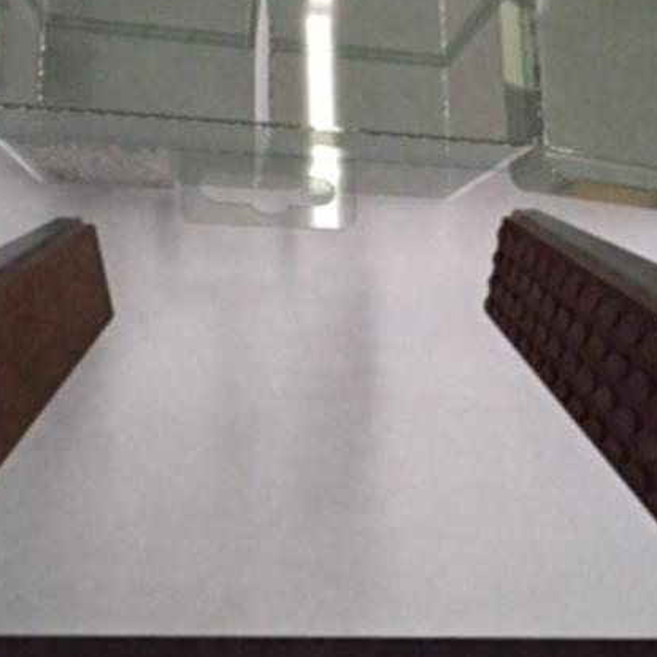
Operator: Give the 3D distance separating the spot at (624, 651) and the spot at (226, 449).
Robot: 11.7 centimetres
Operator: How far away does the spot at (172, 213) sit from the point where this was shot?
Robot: 13.0 centimetres
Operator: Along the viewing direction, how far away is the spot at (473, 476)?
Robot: 14.6 centimetres
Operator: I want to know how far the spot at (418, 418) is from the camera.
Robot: 14.3 centimetres
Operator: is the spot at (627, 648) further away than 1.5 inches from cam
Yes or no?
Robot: No
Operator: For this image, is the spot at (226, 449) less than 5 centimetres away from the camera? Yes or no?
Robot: No
